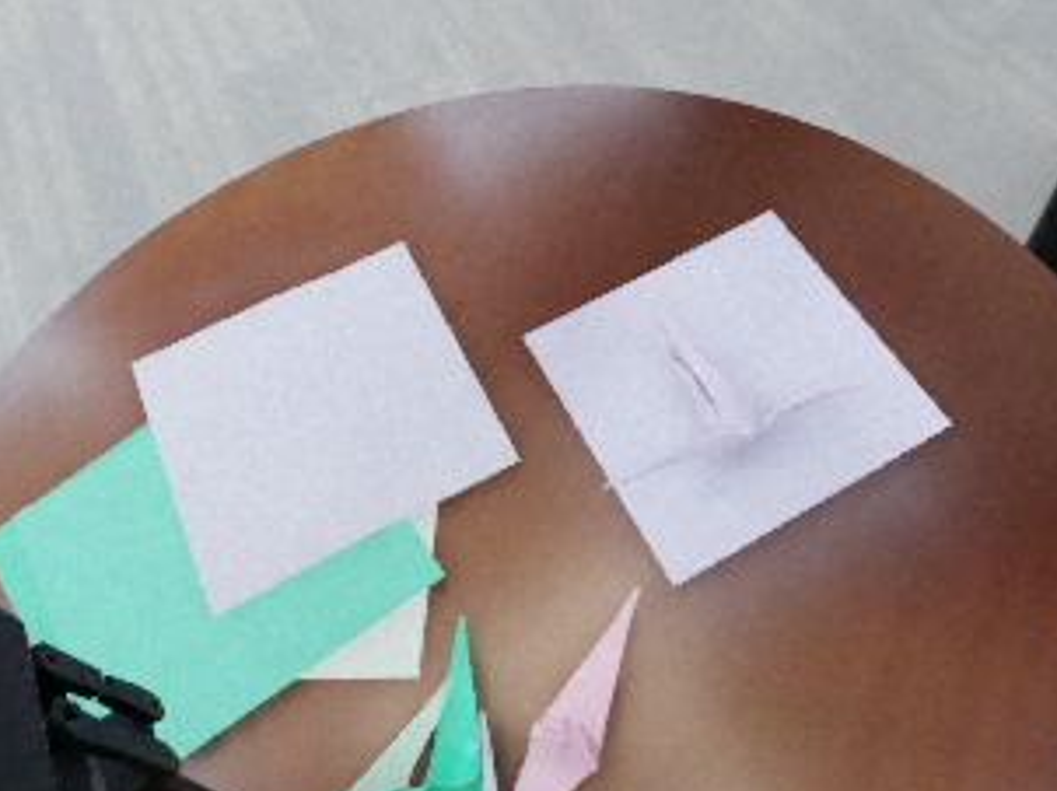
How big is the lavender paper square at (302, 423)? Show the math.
True span ≈ 14.5 cm
Edge pixels: (171, 491), (458, 345)
Span in the image = sqrt((458 - 171)^2 + (491 - 345)^2) = 322 px
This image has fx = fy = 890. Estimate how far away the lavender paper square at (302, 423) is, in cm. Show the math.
Distance from the camera = focal length * true span / span in the image = 890 * 14.5 / 322 = 40.1 cm
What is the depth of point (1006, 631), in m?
0.359
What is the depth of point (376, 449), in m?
0.410
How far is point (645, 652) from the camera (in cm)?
36.5
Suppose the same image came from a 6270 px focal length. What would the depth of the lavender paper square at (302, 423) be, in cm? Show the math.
Distance from the camera = focal length * true span / span in the image = 6270 * 14.5 / 322 = 282.3 cm
